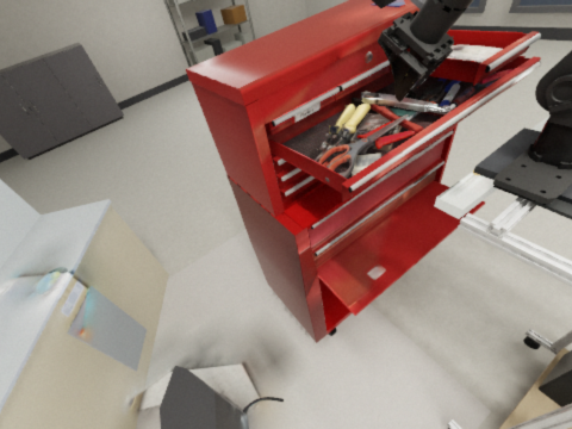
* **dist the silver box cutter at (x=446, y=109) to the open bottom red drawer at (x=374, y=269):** 42 cm
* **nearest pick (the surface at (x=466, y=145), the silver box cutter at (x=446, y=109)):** the silver box cutter at (x=446, y=109)
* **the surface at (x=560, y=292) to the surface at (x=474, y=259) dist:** 29 cm
